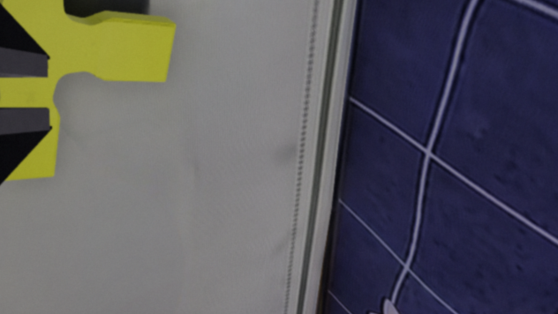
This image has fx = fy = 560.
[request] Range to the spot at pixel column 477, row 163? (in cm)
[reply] around 30.8 cm
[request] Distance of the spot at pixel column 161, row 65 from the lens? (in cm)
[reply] around 26.9 cm
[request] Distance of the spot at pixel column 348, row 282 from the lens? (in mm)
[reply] around 481 mm
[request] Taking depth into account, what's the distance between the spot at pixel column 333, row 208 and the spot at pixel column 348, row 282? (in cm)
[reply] around 6.7 cm
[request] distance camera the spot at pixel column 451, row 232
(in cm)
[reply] around 35.0 cm
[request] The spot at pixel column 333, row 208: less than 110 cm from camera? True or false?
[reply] true
